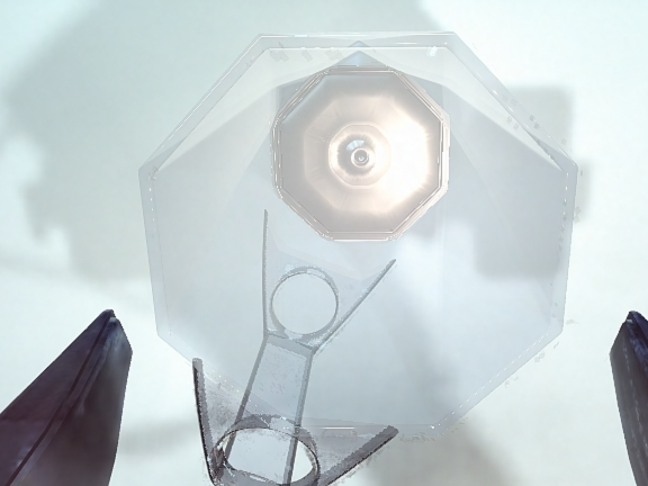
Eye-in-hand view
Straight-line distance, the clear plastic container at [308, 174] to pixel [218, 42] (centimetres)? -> 5.0 cm
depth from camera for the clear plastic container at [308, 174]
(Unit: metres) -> 0.211 m
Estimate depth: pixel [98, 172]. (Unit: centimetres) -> 22.1 cm
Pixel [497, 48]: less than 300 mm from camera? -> Yep
